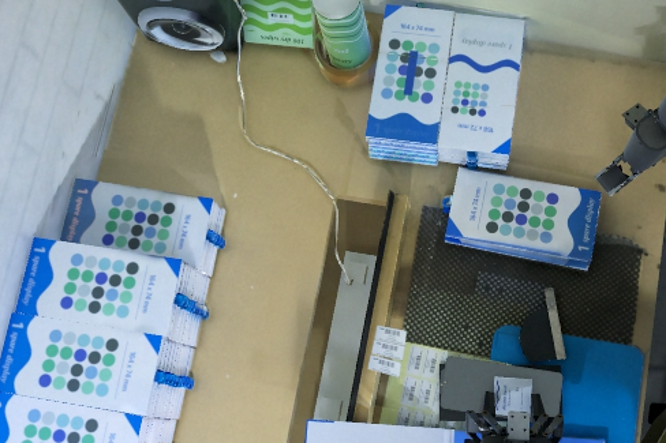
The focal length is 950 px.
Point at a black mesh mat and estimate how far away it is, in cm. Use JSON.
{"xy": [460, 307], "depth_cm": 138.1}
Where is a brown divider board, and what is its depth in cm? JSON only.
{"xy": [391, 266], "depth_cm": 134.3}
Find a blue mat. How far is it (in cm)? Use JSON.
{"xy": [588, 389], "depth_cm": 133.6}
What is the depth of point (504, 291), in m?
1.383
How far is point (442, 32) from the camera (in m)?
1.407
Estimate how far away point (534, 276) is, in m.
1.385
